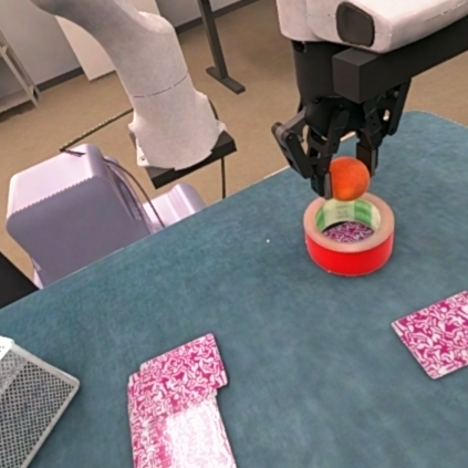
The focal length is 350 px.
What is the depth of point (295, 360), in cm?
35.7
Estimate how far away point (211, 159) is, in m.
0.653
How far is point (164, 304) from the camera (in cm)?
44.9
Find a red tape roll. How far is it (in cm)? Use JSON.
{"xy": [365, 206], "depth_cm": 43.3}
